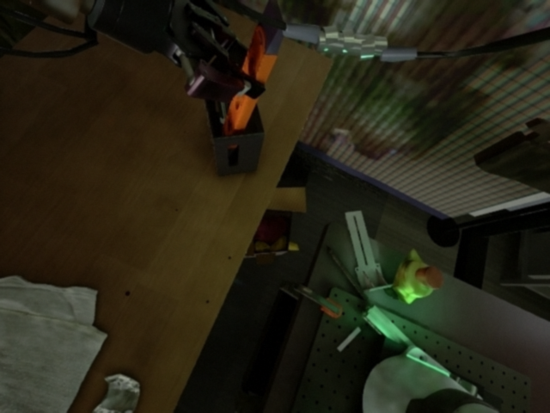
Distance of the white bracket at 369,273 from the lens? 517 mm.
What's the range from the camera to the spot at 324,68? 618 mm.
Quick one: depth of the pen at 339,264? 506 mm.
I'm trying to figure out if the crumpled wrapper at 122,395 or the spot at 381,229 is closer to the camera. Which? The crumpled wrapper at 122,395.
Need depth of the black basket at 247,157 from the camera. 438 mm.
